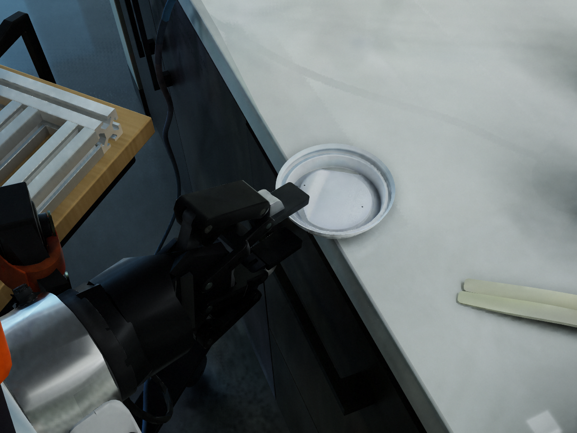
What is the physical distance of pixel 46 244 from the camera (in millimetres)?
384

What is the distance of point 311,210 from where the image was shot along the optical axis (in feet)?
1.567

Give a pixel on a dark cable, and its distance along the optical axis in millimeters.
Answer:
(166, 93), 822 millimeters

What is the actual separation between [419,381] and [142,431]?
800 millimetres

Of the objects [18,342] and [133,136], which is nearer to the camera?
[18,342]

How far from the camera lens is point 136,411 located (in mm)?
439

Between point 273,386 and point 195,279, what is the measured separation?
0.835 metres

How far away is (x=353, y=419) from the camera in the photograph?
62.3cm

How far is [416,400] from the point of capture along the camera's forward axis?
0.409 m

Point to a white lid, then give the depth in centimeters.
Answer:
(366, 204), 48.1 centimeters

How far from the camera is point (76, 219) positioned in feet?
2.104

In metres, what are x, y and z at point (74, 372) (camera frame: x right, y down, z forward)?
(-0.113, 0.082, 0.320)

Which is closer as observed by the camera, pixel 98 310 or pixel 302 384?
pixel 98 310

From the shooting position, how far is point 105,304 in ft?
1.144

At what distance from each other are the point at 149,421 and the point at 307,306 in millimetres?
223

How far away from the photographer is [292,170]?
492 millimetres

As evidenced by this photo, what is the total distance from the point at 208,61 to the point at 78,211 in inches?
8.80

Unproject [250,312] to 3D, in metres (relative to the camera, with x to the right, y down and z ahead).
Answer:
(-0.070, 0.177, 1.121)

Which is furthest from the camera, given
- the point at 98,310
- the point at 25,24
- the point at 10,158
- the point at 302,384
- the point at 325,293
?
the point at 302,384
